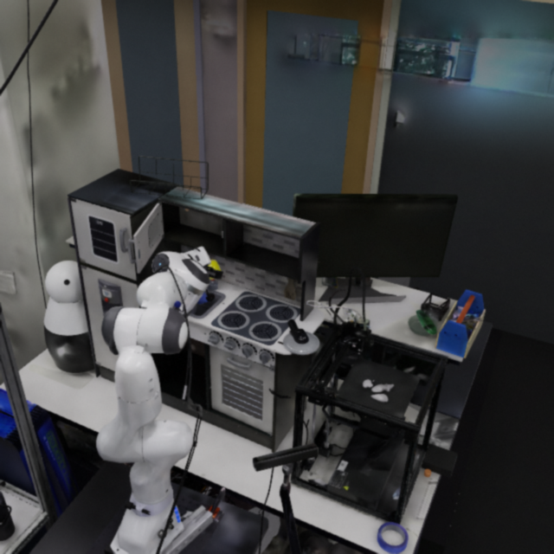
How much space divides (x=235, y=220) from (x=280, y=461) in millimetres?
909

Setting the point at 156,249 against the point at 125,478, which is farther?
the point at 156,249

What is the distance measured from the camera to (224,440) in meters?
2.57

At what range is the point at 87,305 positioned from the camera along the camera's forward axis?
2.64 meters

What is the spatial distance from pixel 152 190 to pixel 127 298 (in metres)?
0.43

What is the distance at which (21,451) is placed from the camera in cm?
238.9

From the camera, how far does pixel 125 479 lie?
2124 mm

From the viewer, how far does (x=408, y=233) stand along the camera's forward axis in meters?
2.47

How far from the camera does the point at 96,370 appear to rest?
111.60 inches

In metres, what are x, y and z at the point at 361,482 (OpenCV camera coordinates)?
(0.304, 0.741, 2.313)

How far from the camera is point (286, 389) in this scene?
7.954 feet

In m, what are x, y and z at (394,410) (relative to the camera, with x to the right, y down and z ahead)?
(0.388, 0.442, 2.122)

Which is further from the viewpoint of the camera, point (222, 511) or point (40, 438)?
point (40, 438)

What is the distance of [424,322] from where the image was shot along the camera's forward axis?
238.8 centimetres

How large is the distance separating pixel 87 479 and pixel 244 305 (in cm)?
116.7

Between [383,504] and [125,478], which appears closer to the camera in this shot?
[125,478]

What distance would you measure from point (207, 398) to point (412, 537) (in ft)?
3.02

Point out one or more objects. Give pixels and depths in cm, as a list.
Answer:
- tool box [455, 337]: 227.2 cm
